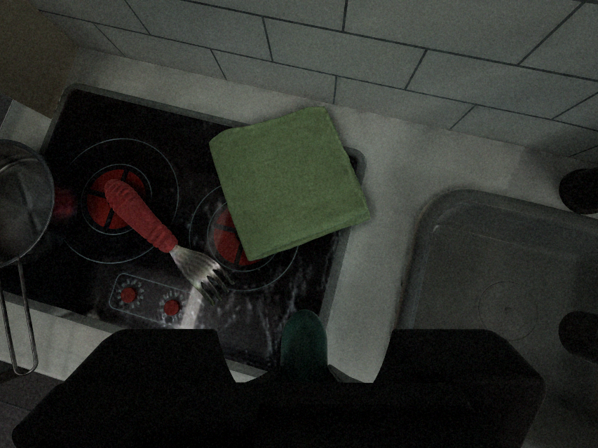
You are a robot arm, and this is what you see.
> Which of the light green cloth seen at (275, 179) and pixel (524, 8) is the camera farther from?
The light green cloth seen at (275, 179) lies farther out.
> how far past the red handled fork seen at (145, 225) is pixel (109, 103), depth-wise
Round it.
The gap is 3 centimeters.
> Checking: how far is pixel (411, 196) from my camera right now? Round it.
Around 21 centimeters.
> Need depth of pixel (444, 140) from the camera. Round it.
I'd estimate 21 centimeters.
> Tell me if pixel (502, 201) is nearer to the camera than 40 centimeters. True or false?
True
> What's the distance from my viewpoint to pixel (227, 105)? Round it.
That's 23 centimeters.
